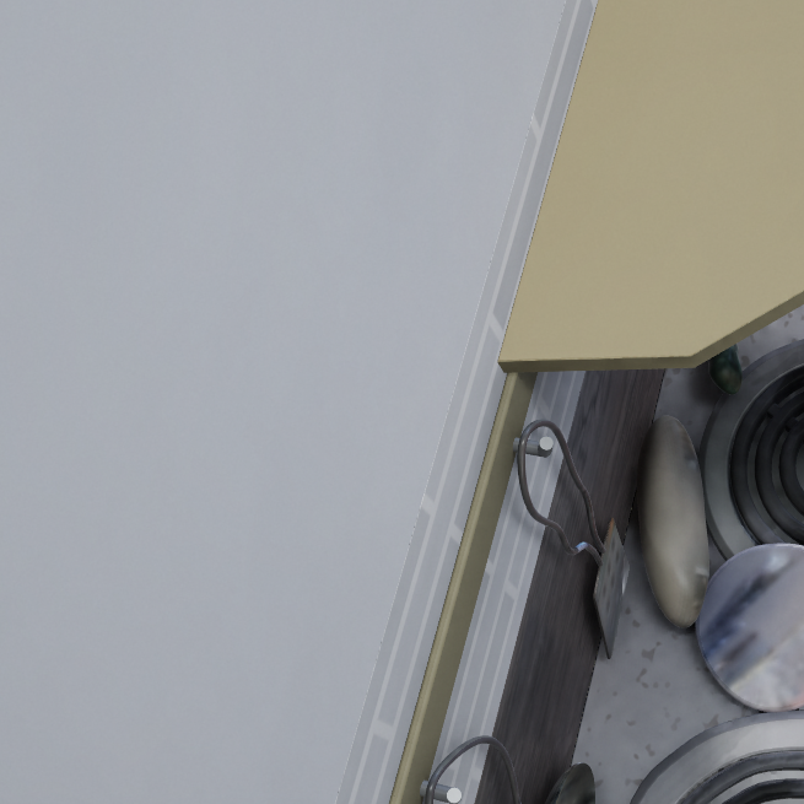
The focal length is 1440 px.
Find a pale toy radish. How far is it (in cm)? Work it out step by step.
Location: (680, 475)
Edges: (662, 416), (682, 628)
Span in the image = √((682 − 662)² + (628 − 416)²) = 213 px
True span ≈ 9.5 cm
Depth = focal length × true span ÷ span in the image = 1440 × 9.5 ÷ 213 = 64.2 cm
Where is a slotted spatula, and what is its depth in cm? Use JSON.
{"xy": [611, 605], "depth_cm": 61.7}
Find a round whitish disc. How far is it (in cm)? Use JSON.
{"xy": [794, 616], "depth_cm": 60.8}
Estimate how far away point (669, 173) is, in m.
0.45
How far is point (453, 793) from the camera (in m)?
0.41
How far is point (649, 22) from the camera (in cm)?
47.3
